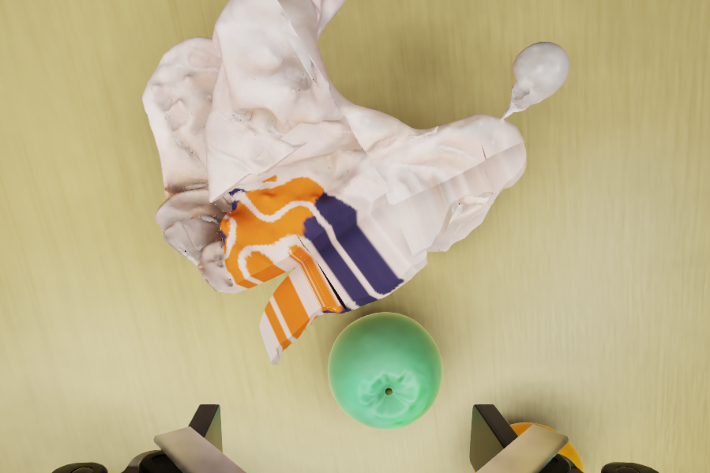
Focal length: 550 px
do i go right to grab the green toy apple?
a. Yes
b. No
a.
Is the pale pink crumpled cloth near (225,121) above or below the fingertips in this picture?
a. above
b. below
a.
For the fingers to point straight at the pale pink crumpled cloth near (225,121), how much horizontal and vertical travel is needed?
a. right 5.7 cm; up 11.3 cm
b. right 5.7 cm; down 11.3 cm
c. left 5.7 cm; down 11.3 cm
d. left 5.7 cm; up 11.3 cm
d.
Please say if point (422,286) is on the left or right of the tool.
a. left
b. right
b.
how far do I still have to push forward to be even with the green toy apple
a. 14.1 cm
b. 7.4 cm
a.
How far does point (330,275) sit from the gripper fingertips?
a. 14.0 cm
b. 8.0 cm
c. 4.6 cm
a.
